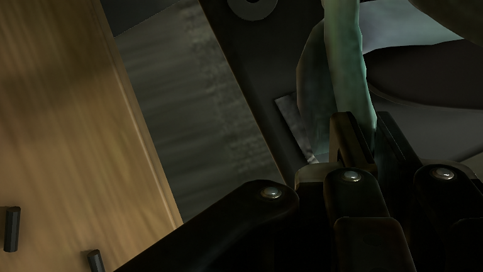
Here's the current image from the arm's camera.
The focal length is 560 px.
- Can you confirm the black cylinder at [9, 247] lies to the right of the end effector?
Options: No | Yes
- No
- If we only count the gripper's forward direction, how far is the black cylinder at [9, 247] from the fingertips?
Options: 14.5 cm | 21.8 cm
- 14.5 cm
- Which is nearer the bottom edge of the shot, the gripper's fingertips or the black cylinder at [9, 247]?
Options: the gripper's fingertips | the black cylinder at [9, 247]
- the black cylinder at [9, 247]
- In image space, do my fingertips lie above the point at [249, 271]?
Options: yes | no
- yes
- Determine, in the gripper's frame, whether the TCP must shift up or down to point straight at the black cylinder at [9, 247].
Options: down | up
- down
